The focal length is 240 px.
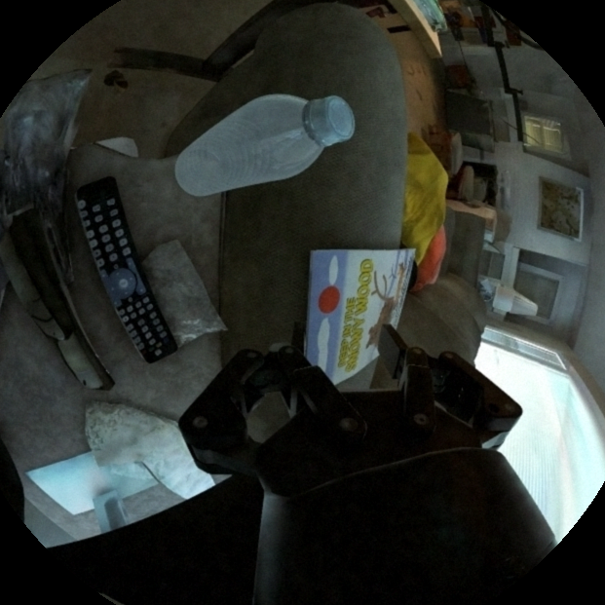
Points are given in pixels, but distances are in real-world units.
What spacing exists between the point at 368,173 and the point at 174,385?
0.347 metres

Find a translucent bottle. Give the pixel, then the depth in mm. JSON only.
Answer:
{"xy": [245, 152], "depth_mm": 125}

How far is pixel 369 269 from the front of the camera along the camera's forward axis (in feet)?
0.792

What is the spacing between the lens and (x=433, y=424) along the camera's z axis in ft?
0.214

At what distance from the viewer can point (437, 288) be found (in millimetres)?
1250

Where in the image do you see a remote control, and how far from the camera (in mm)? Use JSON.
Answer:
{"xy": [144, 334], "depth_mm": 214}

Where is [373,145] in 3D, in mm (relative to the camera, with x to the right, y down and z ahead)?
(75, -164, 211)

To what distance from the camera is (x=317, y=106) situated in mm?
96

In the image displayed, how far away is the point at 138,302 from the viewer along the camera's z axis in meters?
0.201

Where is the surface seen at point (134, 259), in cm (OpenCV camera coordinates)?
(-16.0, -4.1, 19.2)

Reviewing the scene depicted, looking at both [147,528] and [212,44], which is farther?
[212,44]

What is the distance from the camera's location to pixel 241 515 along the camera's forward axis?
7.94 inches

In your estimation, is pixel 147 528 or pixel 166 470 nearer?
pixel 147 528

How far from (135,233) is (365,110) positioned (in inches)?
10.75

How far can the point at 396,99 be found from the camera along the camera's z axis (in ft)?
0.712

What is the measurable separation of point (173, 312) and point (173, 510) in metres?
0.253

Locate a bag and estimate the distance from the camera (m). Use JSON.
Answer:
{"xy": [56, 190], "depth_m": 0.115}

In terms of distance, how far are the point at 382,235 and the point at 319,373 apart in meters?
0.212

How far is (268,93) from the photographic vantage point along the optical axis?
0.199 m

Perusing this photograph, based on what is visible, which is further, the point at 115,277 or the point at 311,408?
the point at 115,277
